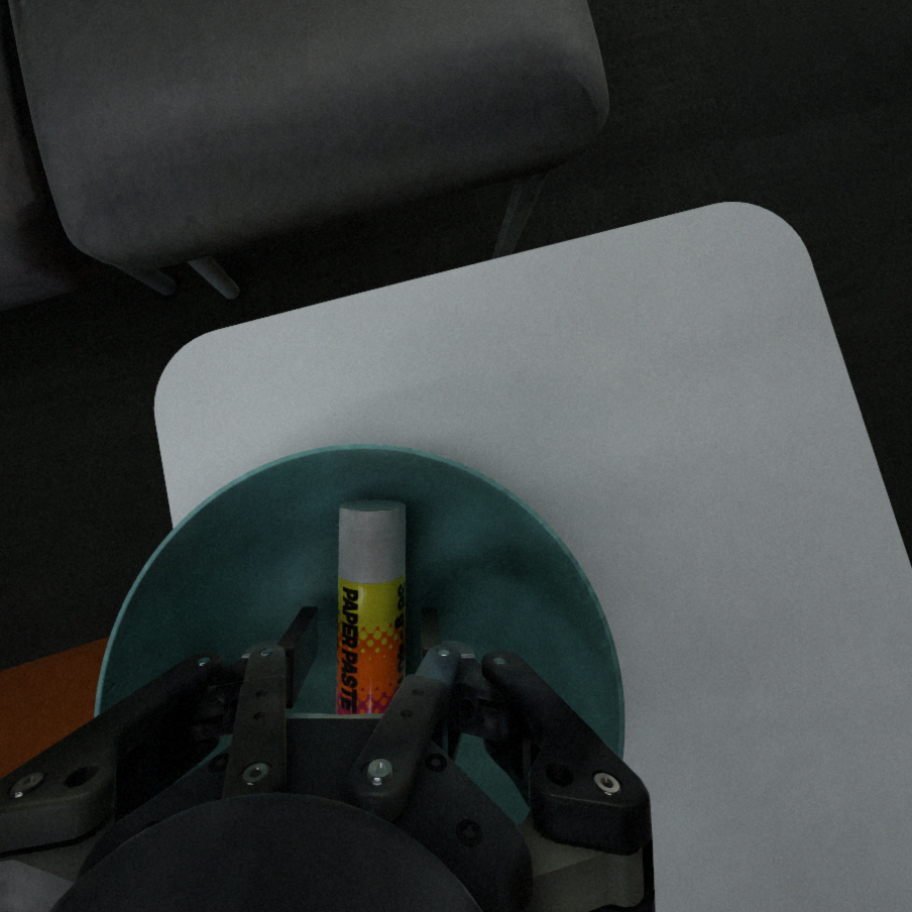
Input: How far would my fingertips travel in a straight line to get to the point at (x=599, y=314), in inches? Number only.
Output: 7.6
Input: What distance is the point at (x=693, y=415) from the robot's fingertips, in inches? Number only.
Output: 7.6
Input: What's the approach-axis offset to the point at (x=856, y=797) from the fingertips, in inches? Number only.
Output: 0.6
Input: lateral delta fingertips to the point at (x=856, y=797)
Report lengths in inches. Number only. Use signs: + is right.
Output: 9.1
Input: How far do you have to raise or lower the gripper, in its own frame, to point straight at the point at (x=856, y=797), in inches? Number only. Use signs: + is down.
Output: 3.3
